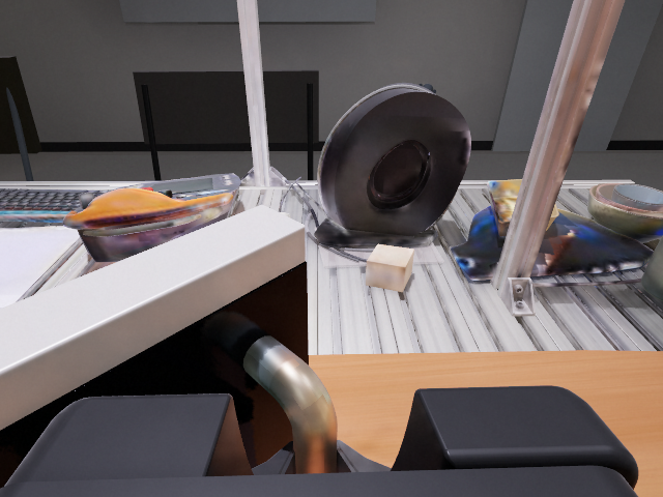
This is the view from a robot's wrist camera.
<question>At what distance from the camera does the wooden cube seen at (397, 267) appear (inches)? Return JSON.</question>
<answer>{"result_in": 20.4}</answer>
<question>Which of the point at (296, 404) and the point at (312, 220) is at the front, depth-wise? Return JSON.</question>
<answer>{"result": "point at (296, 404)"}</answer>
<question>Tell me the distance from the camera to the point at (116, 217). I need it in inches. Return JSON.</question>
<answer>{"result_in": 19.0}</answer>
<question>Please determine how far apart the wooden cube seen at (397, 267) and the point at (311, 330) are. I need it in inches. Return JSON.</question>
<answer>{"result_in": 5.5}</answer>
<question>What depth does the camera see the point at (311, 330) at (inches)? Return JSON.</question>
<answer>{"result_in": 18.5}</answer>
